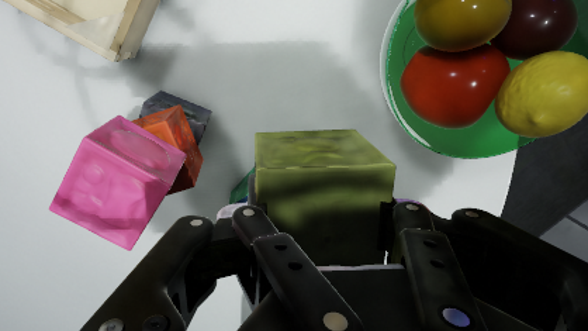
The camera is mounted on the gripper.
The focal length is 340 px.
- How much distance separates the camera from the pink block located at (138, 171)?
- 181 mm
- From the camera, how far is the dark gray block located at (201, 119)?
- 296 mm
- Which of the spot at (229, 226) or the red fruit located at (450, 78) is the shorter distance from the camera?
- the spot at (229, 226)
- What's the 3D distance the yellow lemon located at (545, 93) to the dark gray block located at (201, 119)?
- 251 mm
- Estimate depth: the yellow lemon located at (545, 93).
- 248 mm
